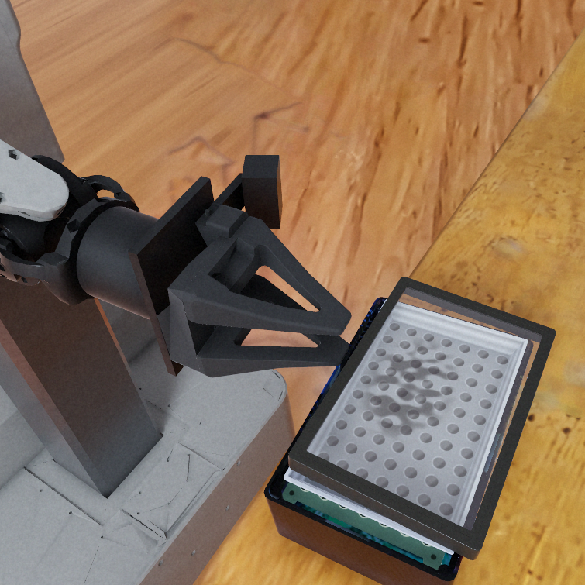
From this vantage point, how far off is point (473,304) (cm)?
Somewhere near 34.9 cm.
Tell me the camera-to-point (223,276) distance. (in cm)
The depth is 32.1 cm.
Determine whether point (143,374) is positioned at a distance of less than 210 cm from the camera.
Yes.
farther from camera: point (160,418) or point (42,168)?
Point (160,418) lies farther out.
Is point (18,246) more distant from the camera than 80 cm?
No.
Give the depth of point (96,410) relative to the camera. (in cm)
It's 80.3 cm away.
